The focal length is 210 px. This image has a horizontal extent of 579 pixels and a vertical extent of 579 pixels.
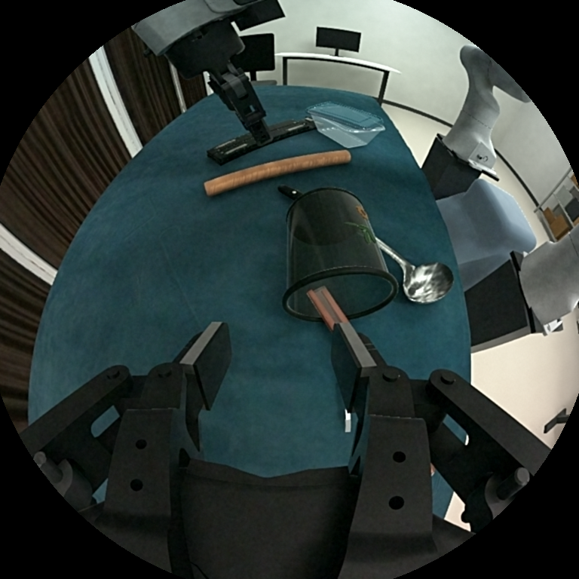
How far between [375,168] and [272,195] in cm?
20.7

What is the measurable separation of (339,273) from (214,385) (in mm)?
93

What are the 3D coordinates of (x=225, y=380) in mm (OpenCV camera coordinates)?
(-63, 88, 187)

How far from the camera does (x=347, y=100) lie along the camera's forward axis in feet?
1.744

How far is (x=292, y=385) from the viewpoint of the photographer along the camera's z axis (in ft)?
0.609

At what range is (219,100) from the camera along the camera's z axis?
54.4cm

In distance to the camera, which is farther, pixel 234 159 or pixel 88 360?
pixel 234 159

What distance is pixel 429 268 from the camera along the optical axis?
224 mm

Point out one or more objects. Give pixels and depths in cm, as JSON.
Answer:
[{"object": "wooden rolling pin", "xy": [211, 185], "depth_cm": 26.9}, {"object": "silver ladle", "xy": [441, 279], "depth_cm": 21.6}, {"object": "teal lid", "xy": [349, 117], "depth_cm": 30.5}, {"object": "long black slab", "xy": [285, 130], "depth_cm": 36.0}, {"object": "black pen holder", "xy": [323, 226], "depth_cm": 15.4}, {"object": "brown chopsticks", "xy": [319, 298], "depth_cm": 20.3}]

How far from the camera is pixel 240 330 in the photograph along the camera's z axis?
20.7 cm

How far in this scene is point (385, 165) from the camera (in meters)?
0.334

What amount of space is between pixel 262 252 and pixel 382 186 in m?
0.236

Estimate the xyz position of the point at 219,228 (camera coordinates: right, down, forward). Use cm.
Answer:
(-9.3, -8.1, 26.2)

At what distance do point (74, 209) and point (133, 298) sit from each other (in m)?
0.629

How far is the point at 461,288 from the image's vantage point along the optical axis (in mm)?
227

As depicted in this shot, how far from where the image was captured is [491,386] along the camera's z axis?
0.717 m

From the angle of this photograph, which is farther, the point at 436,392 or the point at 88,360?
the point at 88,360

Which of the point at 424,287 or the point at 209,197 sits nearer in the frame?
the point at 424,287
